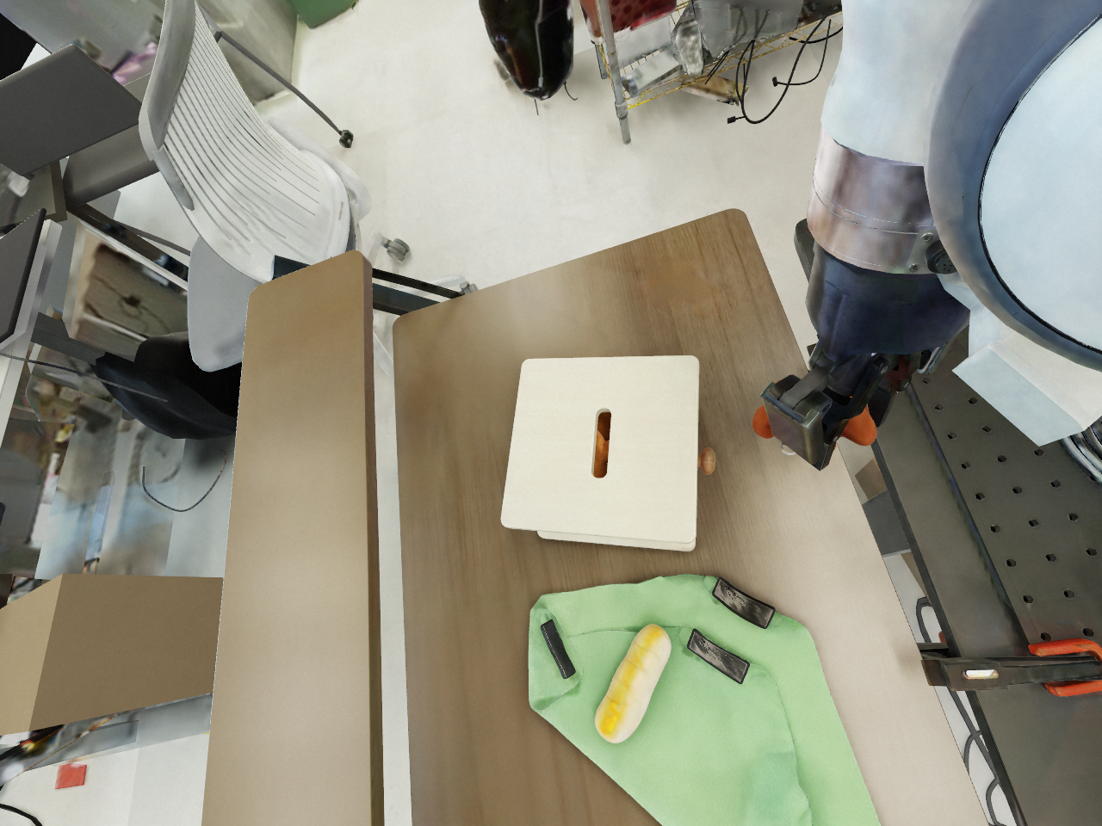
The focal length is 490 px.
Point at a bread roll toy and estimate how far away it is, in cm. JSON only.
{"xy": [629, 710], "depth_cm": 39.9}
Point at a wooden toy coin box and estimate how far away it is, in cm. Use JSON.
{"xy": [560, 416], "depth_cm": 41.1}
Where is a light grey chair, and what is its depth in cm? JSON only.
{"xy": [195, 101], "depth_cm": 75.8}
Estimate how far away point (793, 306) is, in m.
1.237
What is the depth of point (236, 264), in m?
0.891
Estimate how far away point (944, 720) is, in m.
0.365
